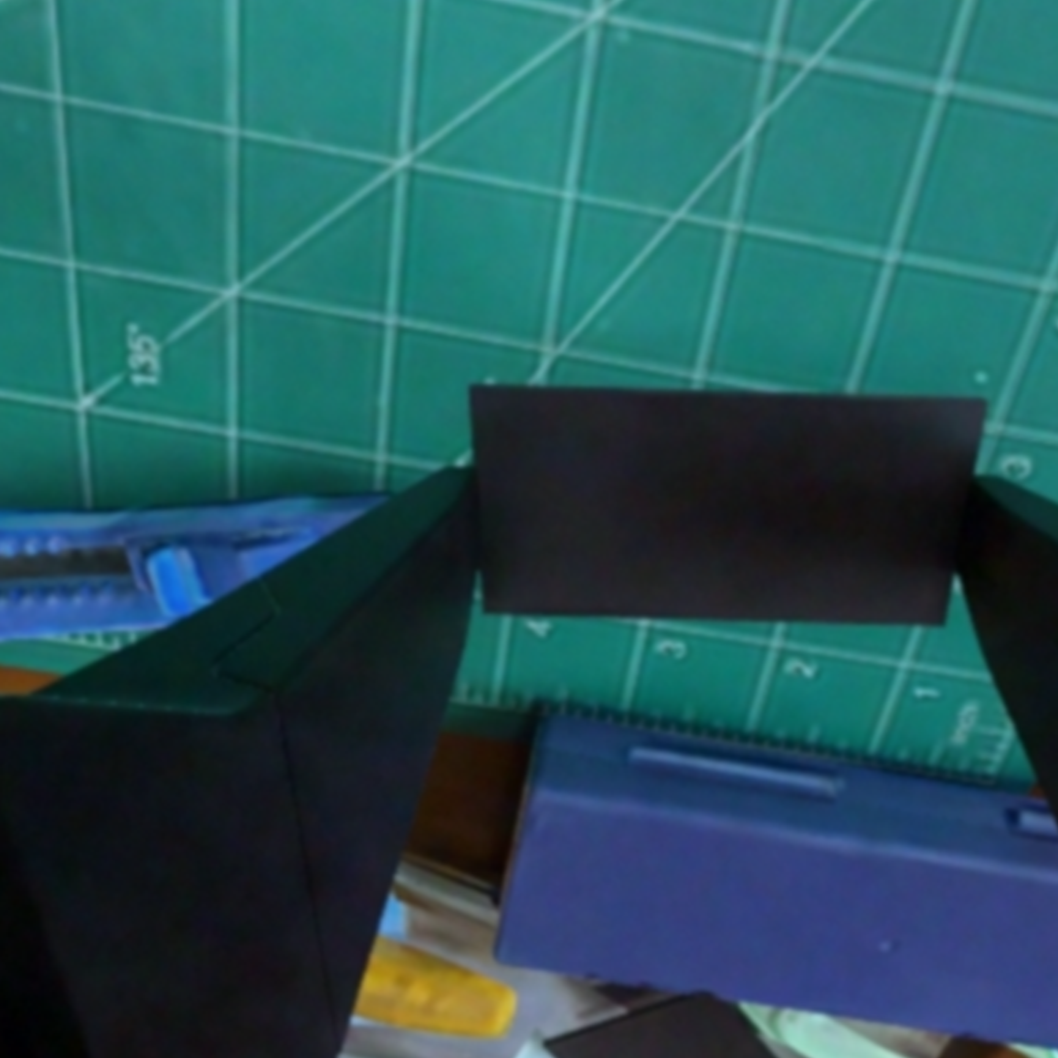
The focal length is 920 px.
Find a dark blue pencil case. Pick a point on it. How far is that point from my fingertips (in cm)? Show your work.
Where the fingertips would meet: pixel (706, 512), depth ≈ 11.2 cm
Dark blue pencil case: pixel (681, 886), depth ≈ 17.2 cm
Forward = object depth - fingertip depth = 17.2 - 11.2 = 6.0 cm
Right of the fingertips ≈ -0.1 cm
Down from the fingertips ≈ 7.7 cm
Distance = √(forward² + right² + down²) = √(6.0² + (-0.1)² + 7.7²) = 9.8 cm
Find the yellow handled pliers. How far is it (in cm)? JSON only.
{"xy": [401, 974], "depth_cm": 19.6}
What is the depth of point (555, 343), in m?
0.149
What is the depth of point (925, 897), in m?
0.172
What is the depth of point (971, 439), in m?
0.104
